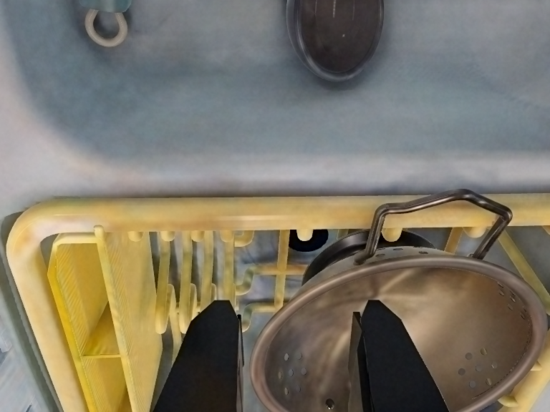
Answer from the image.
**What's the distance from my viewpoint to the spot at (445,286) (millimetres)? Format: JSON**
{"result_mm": 186}

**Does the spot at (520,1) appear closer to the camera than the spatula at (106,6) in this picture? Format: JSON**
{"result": false}

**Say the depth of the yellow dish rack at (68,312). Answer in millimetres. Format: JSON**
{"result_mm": 151}

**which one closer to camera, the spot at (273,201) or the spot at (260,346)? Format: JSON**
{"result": "spot at (273,201)"}

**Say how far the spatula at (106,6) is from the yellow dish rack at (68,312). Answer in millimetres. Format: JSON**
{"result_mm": 92}

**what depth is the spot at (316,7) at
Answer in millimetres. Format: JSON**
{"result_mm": 162}

